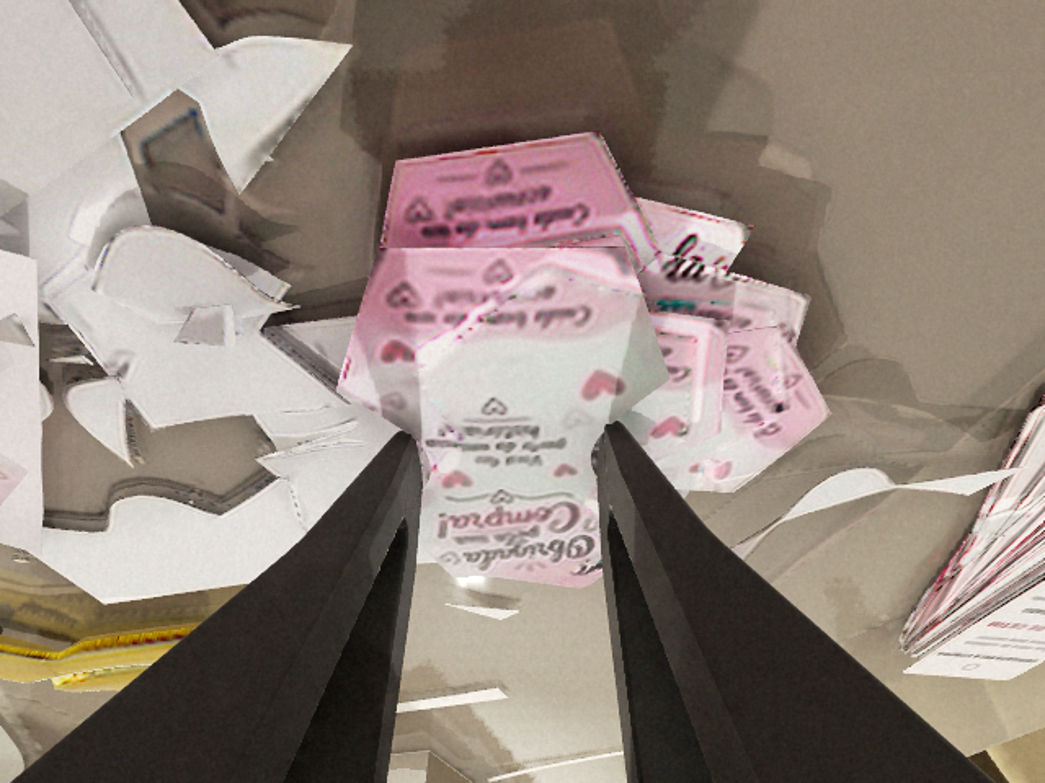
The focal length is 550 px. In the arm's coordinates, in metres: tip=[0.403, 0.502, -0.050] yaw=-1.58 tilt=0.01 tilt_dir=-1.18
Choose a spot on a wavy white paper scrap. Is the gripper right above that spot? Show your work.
Wavy white paper scrap: at (843, 482)
Going straight down, the gripper lands at: (508, 426)
Error right in the picture ≈ 0.070 m
Error up in the picture ≈ -0.017 m
Picture right, in the arm's axes = (cos(yaw), sin(yaw)) = (cos(-1.58), sin(-1.58)) = (-0.009, -1.000)
Picture up, in the arm's axes = (-sin(yaw), cos(yaw)) = (1.000, -0.009)
Move = error right × picture right + error up × picture up = 0.070 × (-0.009, -1.000) + (-0.017) × (1.000, -0.009) = (-0.018, -0.070) m
Target = tip + move = (0.403, 0.502) + (-0.018, -0.070) = (0.385, 0.432) m
Distance to move = √((-0.018)² + (-0.070)²) = 0.072 m
Lined up (within 0.02 m)? 0.072 ≥ 0.02, so no
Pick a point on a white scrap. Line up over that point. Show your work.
White scrap: at (146, 566)
Going straight down, the gripper lands at: (508, 426)
Error right in the picture ≈ -0.102 m
Error up in the picture ≈ -0.064 m
Picture right, in the arm's axes = (cos(yaw), sin(yaw)) = (cos(-1.58), sin(-1.58)) = (-0.009, -1.000)
Picture up, in the arm's axes = (-sin(yaw), cos(yaw)) = (1.000, -0.009)
Move = error right × picture right + error up × picture up = -0.102 × (-0.009, -1.000) + (-0.064) × (1.000, -0.009) = (-0.063, 0.103) m
Target = tip + move = (0.403, 0.502) + (-0.063, 0.103) = (0.340, 0.605) m
Distance to move = √((-0.063)² + 0.103²) = 0.121 m
Lined up before moving (within 0.02 m)? 0.121 ≥ 0.02, so no
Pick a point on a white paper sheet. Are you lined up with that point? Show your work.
White paper sheet: at (133, 44)
Going straight down, the gripper lands at: (508, 426)
Error right in the picture ≈ -0.047 m
Error up in the picture ≈ 0.062 m
Picture right, in the arm's axes = (cos(yaw), sin(yaw)) = (cos(-1.58), sin(-1.58)) = (-0.009, -1.000)
Picture up, in the arm's axes = (-sin(yaw), cos(yaw)) = (1.000, -0.009)
Move = error right × picture right + error up × picture up = -0.047 × (-0.009, -1.000) + 0.062 × (1.000, -0.009) = (0.062, 0.046) m
Target = tip + move = (0.403, 0.502) + (0.062, 0.046) = (0.465, 0.548) m
Distance to move = √(0.062² + 0.046²) = 0.077 m
Lined up (within 0.02 m)? 0.077 ≥ 0.02, so no
